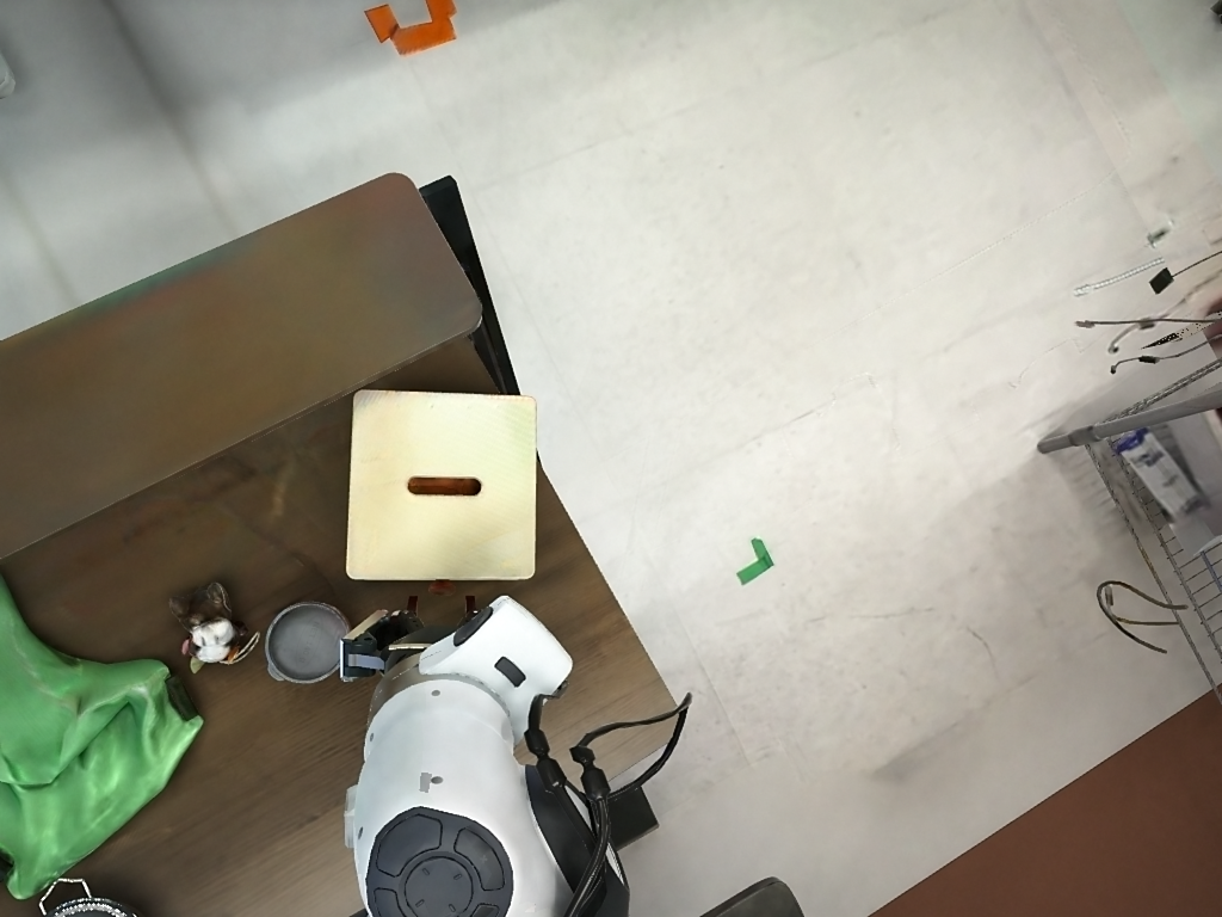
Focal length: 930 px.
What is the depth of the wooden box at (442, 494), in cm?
77.8
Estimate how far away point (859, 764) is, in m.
1.628
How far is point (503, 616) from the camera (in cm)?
57.0
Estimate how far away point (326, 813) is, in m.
0.800
